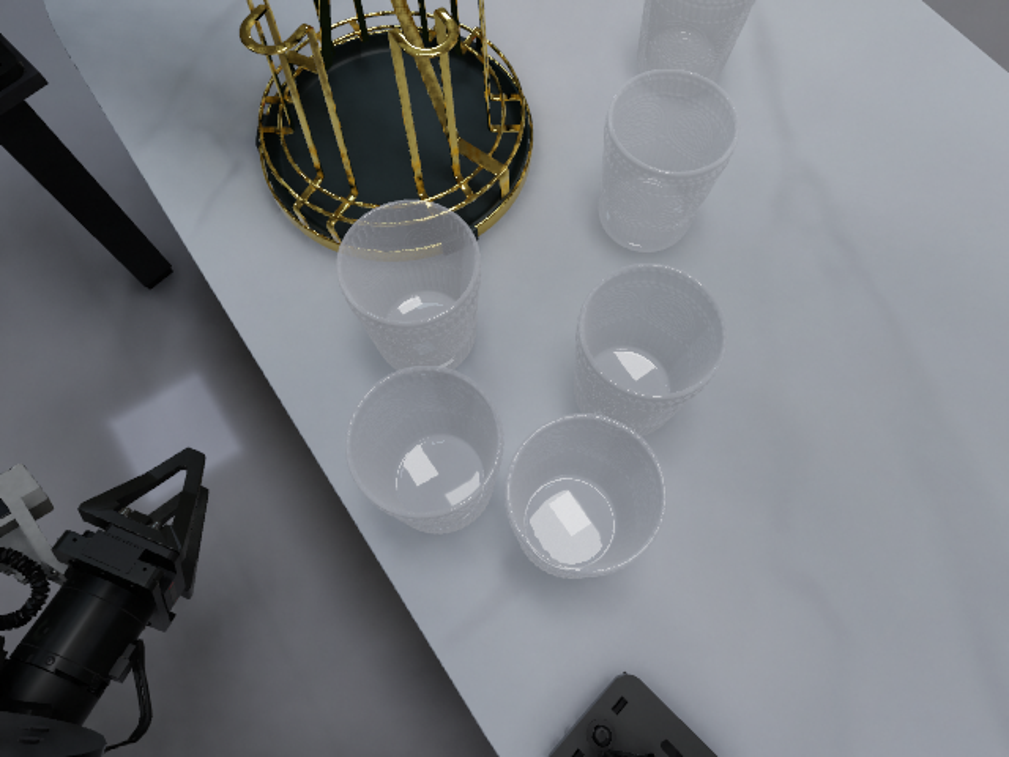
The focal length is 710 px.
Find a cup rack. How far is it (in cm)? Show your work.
Pixel: (462, 142)
Edge pixels: (257, 128), (529, 107)
Size in the image = sqrt((529 - 257)^2 + (128 - 107)^2) = 273 px
Real size ≈ 19.2 cm
Distance = focal length * real size / size in the image = 710 * 19.2 / 273 = 49.9 cm
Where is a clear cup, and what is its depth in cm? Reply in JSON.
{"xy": [420, 423], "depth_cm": 42.2}
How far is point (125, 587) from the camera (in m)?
0.439
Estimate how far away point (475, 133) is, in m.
0.533
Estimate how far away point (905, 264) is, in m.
0.497
